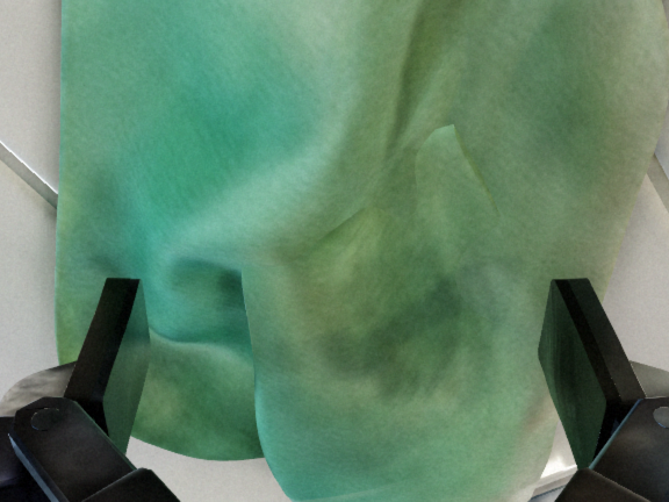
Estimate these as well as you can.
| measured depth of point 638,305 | 0.209 m |
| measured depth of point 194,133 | 0.153 m |
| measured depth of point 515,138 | 0.170 m |
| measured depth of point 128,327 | 0.156 m |
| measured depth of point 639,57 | 0.158 m |
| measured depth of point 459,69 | 0.161 m |
